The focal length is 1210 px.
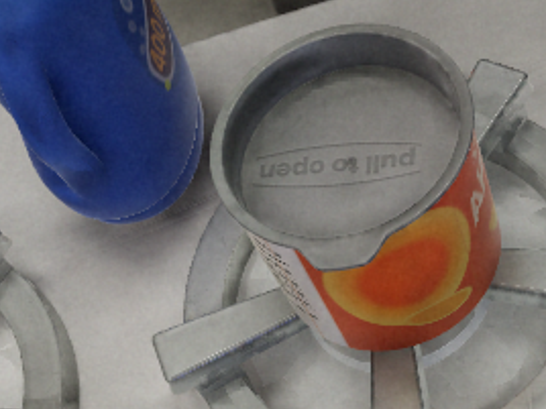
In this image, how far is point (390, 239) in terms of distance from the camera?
0.28 metres

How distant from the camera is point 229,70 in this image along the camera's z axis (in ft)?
1.41

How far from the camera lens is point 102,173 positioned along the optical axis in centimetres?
36.8

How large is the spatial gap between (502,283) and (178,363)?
0.09 meters

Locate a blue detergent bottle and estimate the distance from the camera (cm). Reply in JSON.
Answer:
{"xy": [119, 62], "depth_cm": 35.5}

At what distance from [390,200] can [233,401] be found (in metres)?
0.09

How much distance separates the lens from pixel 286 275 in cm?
30.3

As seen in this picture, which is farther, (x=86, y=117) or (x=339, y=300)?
(x=86, y=117)

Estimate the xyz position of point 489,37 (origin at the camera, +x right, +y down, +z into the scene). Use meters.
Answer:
(0.072, -0.055, 0.403)

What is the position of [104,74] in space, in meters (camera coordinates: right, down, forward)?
(-0.048, -0.037, 0.352)

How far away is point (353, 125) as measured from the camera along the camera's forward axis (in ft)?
1.02

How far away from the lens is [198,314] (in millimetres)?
364

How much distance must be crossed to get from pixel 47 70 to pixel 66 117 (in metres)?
0.02

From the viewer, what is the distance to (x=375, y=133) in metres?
0.31

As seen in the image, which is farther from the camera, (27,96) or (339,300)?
(27,96)

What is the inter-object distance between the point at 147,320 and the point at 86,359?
0.074ft

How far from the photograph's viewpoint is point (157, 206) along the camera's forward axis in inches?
15.52
